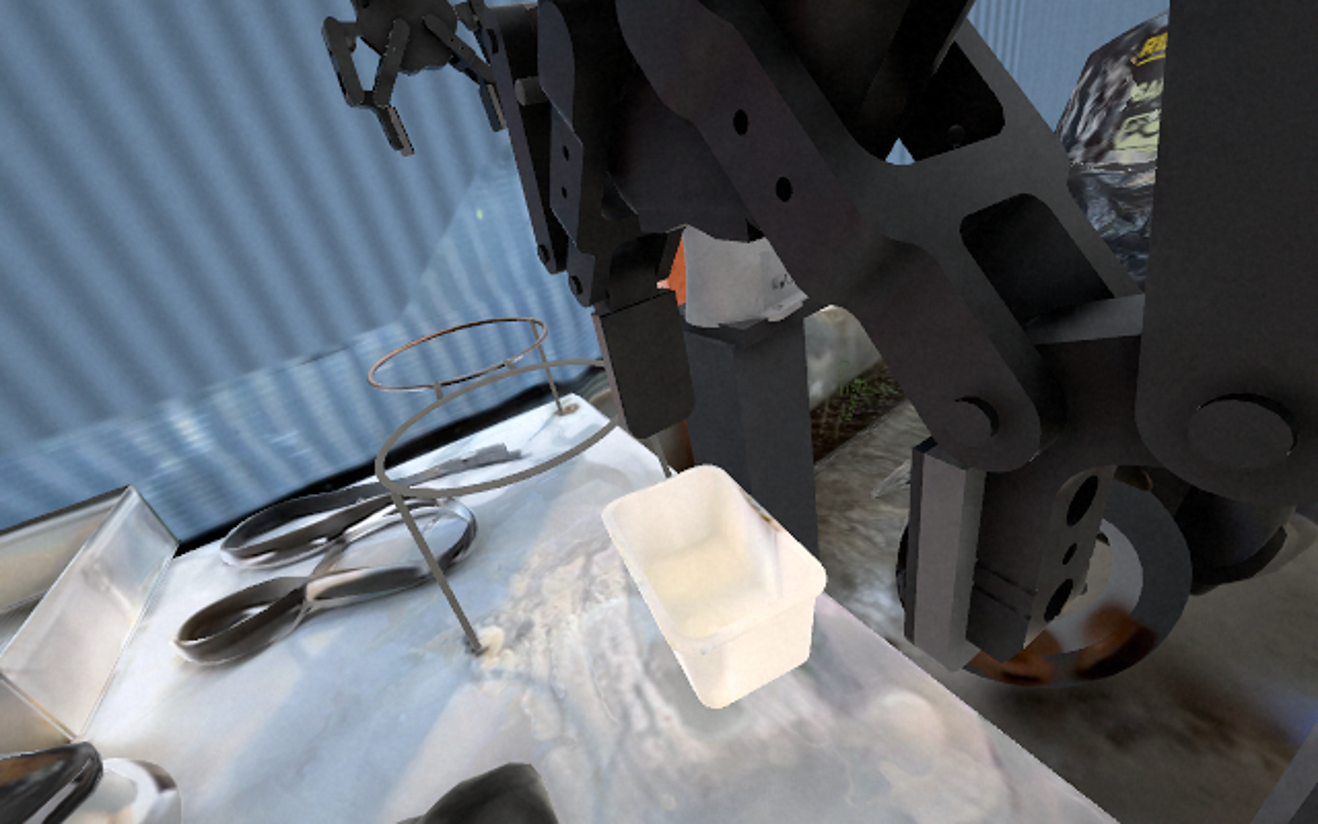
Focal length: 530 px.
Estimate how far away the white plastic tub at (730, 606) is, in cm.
31.3
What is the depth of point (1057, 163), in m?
0.06
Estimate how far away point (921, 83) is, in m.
0.06
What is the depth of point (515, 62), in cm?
11.6
